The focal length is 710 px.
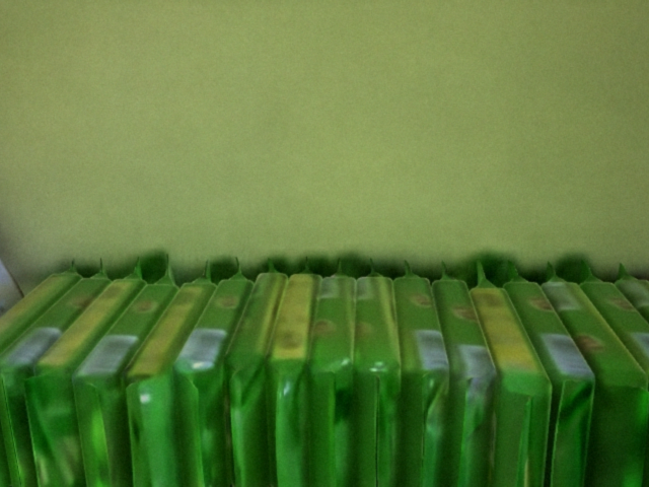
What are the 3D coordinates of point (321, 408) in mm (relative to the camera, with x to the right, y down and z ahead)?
(-1, 51, 221)

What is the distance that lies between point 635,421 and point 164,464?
14.2 centimetres

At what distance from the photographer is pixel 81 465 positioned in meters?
0.230

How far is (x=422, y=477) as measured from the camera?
0.219 m

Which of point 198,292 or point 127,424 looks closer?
point 127,424

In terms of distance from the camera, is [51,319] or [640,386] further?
[51,319]

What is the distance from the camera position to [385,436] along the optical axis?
0.730ft

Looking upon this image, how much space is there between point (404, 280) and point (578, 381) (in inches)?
3.59

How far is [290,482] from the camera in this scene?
0.746 ft

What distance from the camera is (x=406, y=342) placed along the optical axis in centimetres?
23.3

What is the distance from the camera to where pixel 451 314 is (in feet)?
0.835

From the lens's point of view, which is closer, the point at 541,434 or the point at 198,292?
the point at 541,434

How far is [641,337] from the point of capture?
23.5cm

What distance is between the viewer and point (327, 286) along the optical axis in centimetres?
28.1

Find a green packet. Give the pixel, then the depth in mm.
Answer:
(147, 378), 213 mm

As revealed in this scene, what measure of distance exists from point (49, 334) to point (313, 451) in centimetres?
9.9

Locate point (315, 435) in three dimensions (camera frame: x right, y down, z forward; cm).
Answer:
(-0.3, 6.1, 22.6)

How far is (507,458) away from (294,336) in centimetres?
7.7
